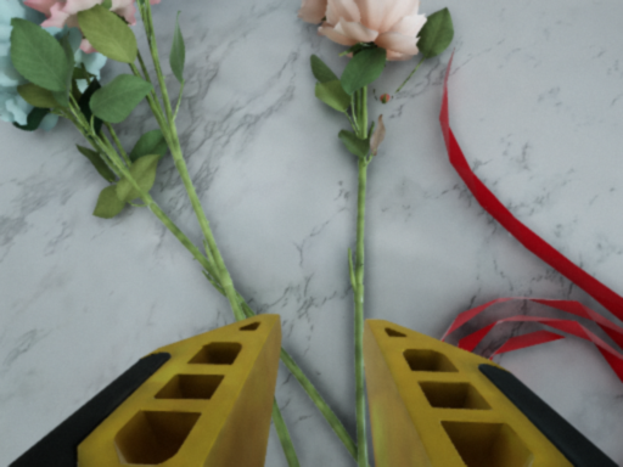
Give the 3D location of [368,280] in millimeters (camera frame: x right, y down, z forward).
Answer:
(35, 29, 174)

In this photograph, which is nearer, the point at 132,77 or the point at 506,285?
the point at 506,285

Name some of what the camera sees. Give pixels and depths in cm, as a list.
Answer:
- peach flower stem (368,22): 18.6 cm
- light blue flower (40,66): 19.7 cm
- red ribbon (456,159): 18.3 cm
- pink flowers (93,24): 19.7 cm

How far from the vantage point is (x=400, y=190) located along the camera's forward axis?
0.190m

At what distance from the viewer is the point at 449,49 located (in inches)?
8.79

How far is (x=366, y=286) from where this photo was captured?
0.173 metres

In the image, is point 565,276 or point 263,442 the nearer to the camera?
point 263,442

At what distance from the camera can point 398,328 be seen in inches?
3.20

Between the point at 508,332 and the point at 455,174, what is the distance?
0.101 m

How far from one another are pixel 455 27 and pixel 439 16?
1.7 centimetres

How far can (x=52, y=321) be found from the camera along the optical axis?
0.192 m

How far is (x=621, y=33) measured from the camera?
0.681 feet

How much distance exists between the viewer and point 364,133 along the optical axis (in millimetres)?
196

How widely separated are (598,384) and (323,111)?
0.233 m

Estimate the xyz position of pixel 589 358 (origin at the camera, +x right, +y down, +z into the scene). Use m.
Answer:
(0.145, 0.065, 0.146)

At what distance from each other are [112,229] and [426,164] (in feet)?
0.764

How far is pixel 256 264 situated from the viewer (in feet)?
0.611

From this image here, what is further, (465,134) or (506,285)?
(465,134)
